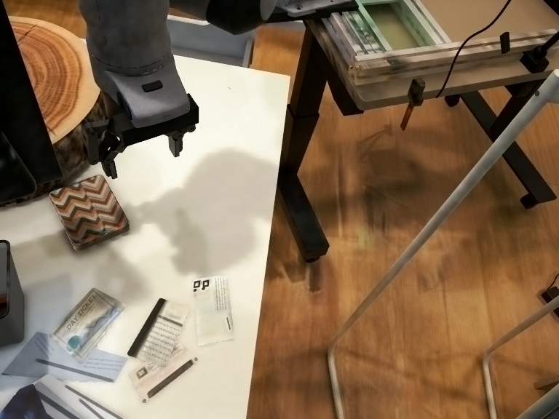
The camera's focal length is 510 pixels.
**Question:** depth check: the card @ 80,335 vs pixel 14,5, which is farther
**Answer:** Pixel 14,5 sits farther back.

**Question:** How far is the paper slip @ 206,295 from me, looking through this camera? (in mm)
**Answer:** I'd estimate 692 millimeters.

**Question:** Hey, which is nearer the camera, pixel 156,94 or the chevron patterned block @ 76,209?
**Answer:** Pixel 156,94 is nearer the lens.

